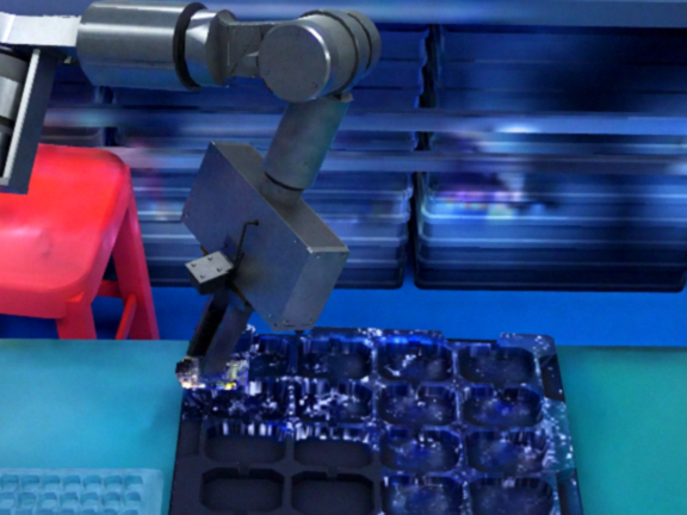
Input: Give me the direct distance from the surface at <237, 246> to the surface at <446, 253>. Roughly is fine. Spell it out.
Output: one hundred thirty-eight centimetres
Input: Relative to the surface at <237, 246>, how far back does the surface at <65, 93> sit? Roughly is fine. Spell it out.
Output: one hundred seven centimetres
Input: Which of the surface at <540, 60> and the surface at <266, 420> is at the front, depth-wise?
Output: the surface at <266, 420>
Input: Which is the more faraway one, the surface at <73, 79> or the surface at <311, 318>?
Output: the surface at <73, 79>
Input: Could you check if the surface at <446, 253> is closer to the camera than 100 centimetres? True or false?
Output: false
